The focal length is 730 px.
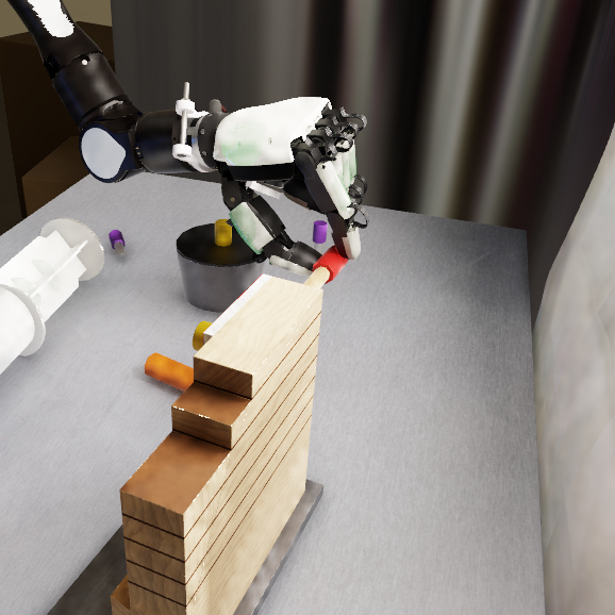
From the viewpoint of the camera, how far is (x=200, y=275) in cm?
71.2

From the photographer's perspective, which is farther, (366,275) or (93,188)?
(93,188)

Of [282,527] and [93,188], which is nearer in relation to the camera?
[282,527]

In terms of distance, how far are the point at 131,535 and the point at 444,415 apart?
0.344 metres

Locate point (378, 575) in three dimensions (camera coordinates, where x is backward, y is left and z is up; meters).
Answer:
(-0.476, -0.046, -0.174)

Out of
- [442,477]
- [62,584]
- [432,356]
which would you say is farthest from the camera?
[432,356]

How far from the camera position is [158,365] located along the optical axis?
0.622 m

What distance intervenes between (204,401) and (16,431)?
0.904 feet

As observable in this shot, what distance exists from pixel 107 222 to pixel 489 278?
1.523ft

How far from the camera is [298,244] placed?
2.100 feet

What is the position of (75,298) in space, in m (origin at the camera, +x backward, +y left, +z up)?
(-0.743, 0.239, 0.009)

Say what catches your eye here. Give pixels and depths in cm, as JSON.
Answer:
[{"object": "red-tipped wooden stick", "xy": [328, 263], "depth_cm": 60.8}, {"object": "upright wooden block", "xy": [248, 509], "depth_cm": 40.6}]

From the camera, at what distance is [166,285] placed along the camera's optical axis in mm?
777

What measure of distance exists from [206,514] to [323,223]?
522 millimetres

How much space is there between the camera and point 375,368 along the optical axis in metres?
0.674

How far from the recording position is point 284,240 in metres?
0.647

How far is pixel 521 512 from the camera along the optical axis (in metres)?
0.533

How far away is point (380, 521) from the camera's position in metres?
0.515
